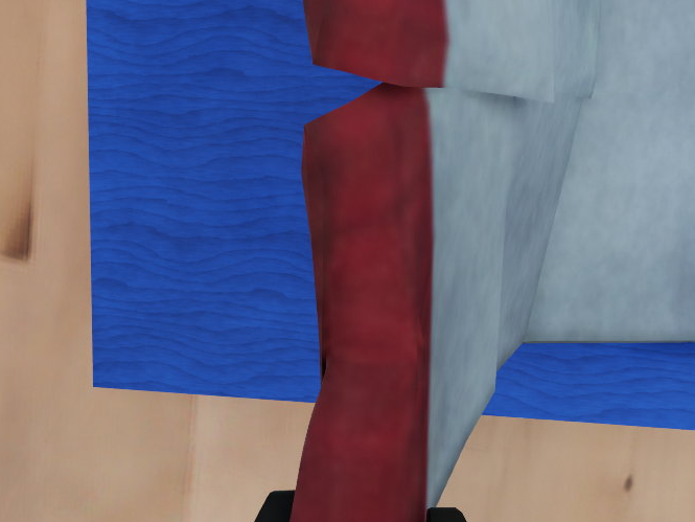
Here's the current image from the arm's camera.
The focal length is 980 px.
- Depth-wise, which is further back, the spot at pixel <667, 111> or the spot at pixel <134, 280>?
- the spot at pixel <134, 280>
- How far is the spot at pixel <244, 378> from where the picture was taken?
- roughly 36.8 centimeters
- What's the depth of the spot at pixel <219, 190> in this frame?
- roughly 36.4 centimeters
